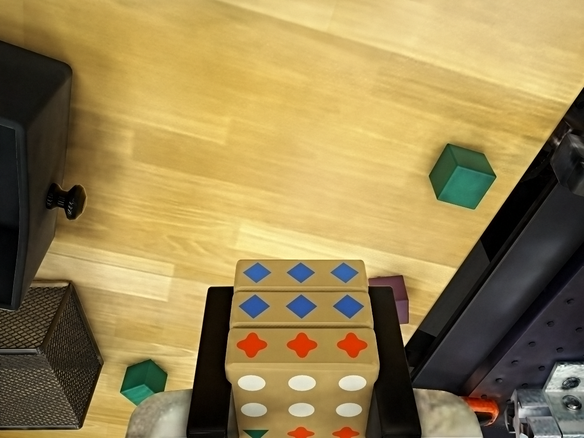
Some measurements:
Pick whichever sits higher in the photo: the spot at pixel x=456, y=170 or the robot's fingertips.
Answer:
The spot at pixel x=456, y=170.
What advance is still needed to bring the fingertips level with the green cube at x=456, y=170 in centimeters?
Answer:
About 15.9 centimeters.
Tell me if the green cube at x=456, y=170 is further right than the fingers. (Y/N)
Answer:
Y.
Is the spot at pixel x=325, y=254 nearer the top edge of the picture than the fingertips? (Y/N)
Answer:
Y.
